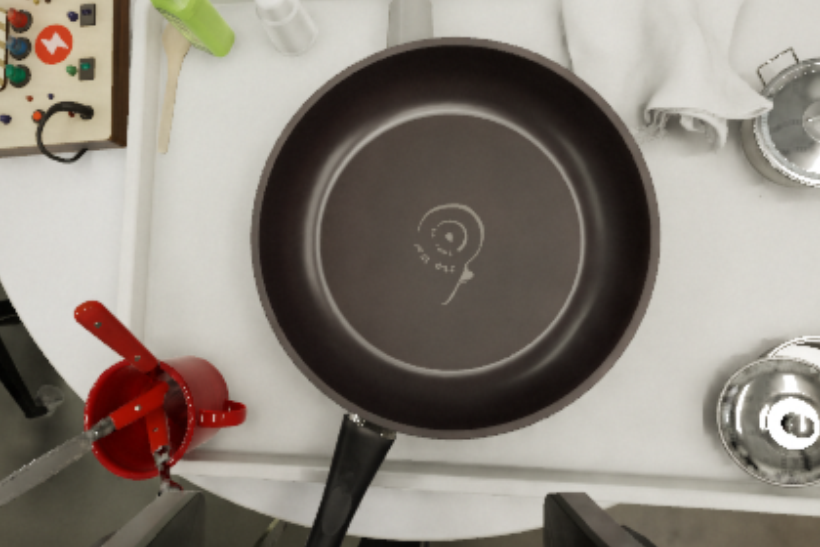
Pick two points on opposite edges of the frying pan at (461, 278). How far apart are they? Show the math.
Physical size ≈ 28.7 cm
Opposite edges: (273, 330), (651, 294)
Apparent size = √((651 - 273)² + (330 - 294)²) = 380 px
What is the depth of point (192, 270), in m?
0.51
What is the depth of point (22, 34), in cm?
53.2
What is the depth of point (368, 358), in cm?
47.2
